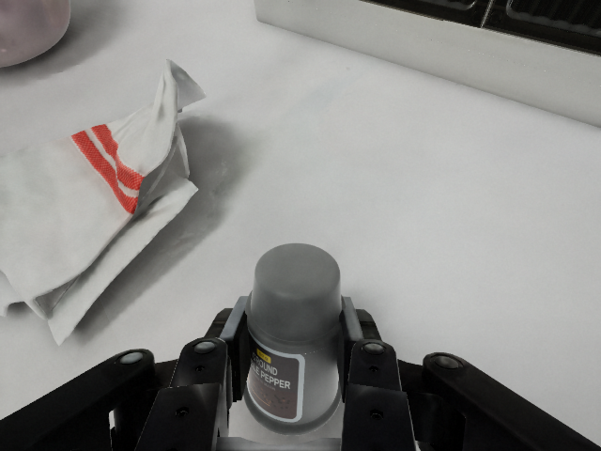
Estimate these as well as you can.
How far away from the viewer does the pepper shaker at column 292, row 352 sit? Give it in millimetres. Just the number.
104
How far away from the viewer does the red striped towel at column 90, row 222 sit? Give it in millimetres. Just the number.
195
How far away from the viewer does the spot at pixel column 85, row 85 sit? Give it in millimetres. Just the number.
320
